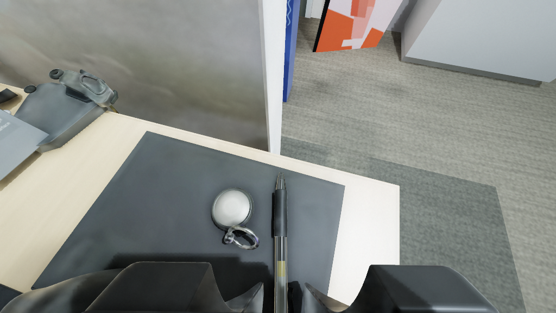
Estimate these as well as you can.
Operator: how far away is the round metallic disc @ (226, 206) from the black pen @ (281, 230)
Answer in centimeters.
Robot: ~4.9 centimeters
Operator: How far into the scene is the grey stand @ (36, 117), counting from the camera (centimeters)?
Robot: ~21.8 centimeters
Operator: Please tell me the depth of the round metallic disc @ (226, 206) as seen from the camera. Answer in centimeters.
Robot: ~16.1 centimeters
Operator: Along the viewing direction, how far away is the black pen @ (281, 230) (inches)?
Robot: ~6.0 inches
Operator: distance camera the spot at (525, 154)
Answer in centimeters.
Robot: ~107.7 centimeters
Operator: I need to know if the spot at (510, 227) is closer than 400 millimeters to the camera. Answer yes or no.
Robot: No
